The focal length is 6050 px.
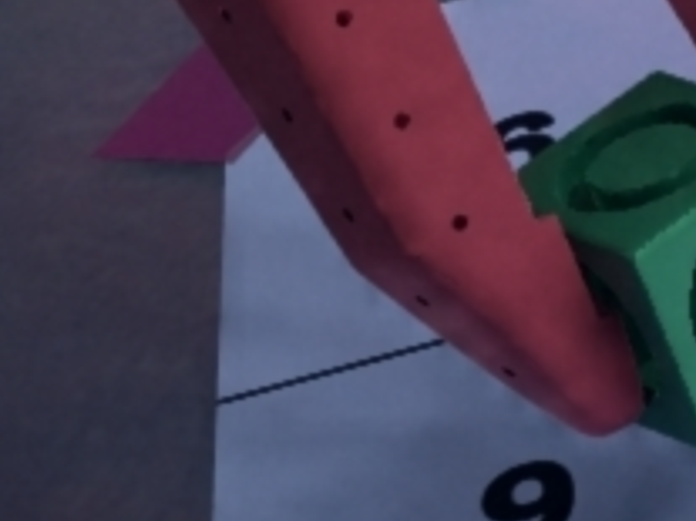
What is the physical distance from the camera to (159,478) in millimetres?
571

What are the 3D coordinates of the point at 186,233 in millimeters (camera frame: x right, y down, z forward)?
(-16, -3, 605)

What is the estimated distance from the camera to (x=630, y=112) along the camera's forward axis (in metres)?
0.529

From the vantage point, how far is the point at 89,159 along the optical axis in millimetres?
622

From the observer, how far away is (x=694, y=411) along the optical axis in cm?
51.6

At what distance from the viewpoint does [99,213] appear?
61.3 centimetres

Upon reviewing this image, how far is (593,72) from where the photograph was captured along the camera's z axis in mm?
603

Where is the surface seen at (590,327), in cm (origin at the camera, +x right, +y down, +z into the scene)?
(2.1, 0.6, 51.5)

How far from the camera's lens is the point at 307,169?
0.514 m

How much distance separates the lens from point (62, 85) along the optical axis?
63.6 centimetres

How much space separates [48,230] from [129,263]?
14 mm

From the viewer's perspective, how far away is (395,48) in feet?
1.664

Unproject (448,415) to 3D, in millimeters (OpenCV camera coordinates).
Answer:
(9, 14, 563)
